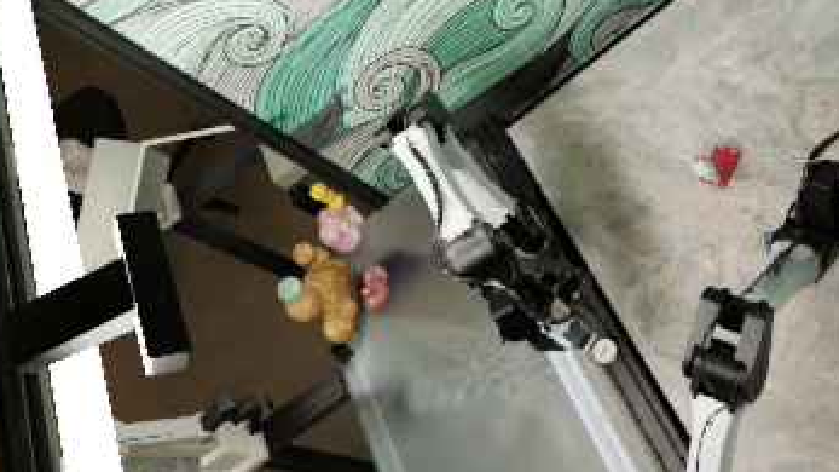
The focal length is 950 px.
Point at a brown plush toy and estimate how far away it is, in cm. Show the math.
Pixel: (325, 279)
Opposite edges: (307, 321), (343, 261)
Size in the image = sqrt((343 - 307)^2 + (321 - 261)^2) = 70 px
Physical size ≈ 14.0 cm
Distance from the camera = focal length * physical size / size in the image = 950 * 14.0 / 70 = 190.0 cm
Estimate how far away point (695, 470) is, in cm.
123.9
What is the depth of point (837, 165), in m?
1.382
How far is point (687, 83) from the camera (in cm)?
172.5
